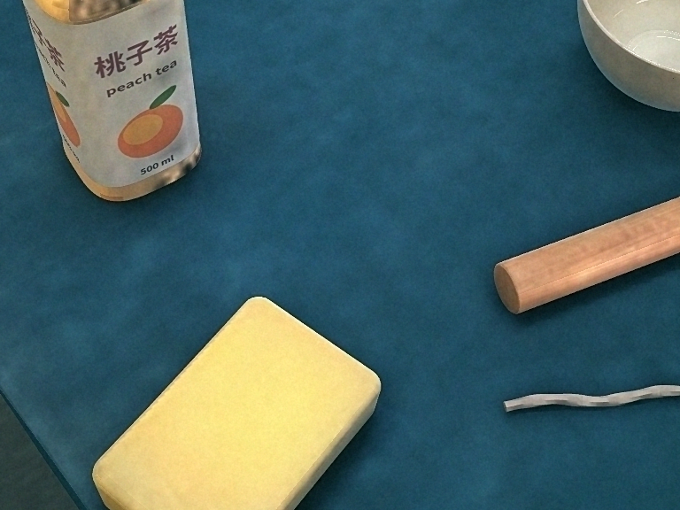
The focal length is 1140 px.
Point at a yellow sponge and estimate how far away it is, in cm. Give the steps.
Pixel: (264, 366)
Edge pixels: (175, 378), (303, 498)
Apparent span = √((303 − 175)² + (498 − 378)²) = 175 px
True span ≈ 7.3 cm
Distance = focal length × true span / apparent span = 1140 × 7.3 / 175 = 47.6 cm
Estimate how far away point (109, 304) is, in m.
0.537
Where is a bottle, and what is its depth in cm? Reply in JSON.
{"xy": [135, 48], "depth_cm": 48.4}
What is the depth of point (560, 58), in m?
0.625
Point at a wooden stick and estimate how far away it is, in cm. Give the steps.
Pixel: (533, 287)
Edge pixels: (584, 232), (602, 281)
Apparent span = √((602 − 584)² + (281 − 232)²) = 52 px
True span ≈ 2.5 cm
Distance = focal length × true span / apparent span = 1140 × 2.5 / 52 = 54.8 cm
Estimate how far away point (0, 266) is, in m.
0.546
